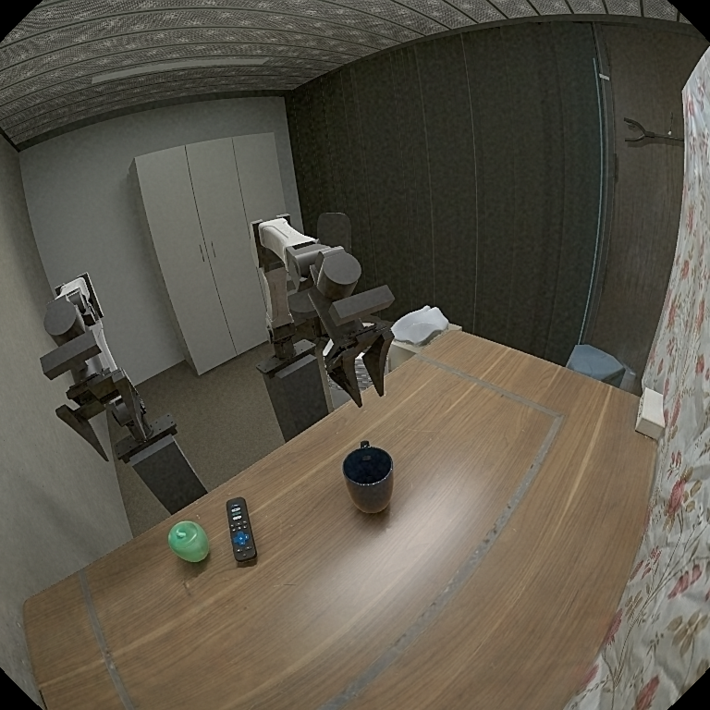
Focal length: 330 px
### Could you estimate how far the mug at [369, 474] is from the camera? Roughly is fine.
58 cm

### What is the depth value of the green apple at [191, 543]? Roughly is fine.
43 cm

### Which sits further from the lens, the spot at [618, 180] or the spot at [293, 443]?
The spot at [618, 180]

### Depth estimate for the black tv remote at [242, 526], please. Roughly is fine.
51 cm

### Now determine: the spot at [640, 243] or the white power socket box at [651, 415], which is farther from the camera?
The spot at [640, 243]

